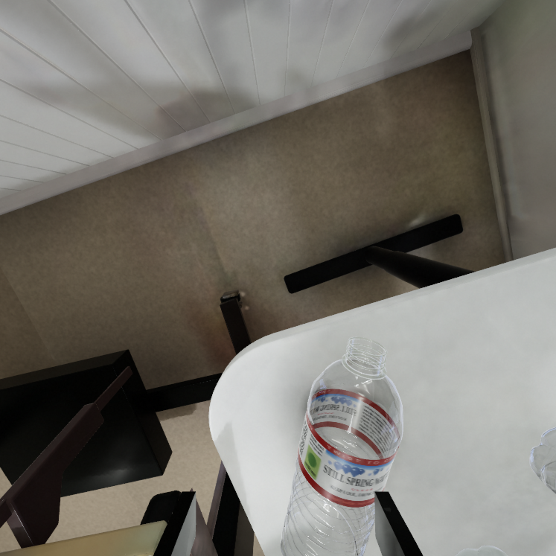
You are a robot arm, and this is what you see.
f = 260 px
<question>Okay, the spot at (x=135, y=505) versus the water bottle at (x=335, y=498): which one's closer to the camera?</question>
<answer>The water bottle at (x=335, y=498), it seems.</answer>
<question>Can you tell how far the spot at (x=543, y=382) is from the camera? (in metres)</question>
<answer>The depth is 0.217 m.</answer>
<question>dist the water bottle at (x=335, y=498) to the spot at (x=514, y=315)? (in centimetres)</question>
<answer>Around 19.0 cm, point to point.</answer>
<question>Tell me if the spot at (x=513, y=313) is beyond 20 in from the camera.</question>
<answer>no</answer>
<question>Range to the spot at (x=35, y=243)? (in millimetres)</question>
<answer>Maybe 928 mm.</answer>
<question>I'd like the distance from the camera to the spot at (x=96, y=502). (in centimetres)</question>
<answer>Close to 119.1 cm.</answer>
